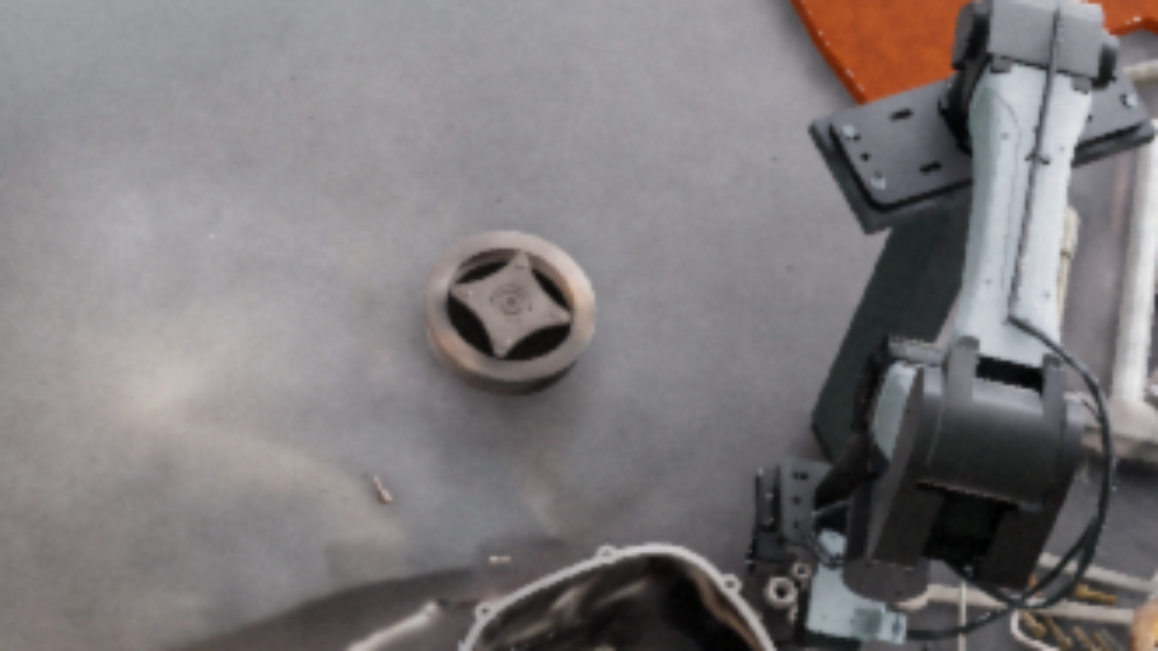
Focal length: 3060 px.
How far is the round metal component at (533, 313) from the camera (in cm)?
220.9
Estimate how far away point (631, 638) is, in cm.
215.0
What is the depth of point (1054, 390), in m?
1.666
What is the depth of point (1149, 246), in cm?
237.6
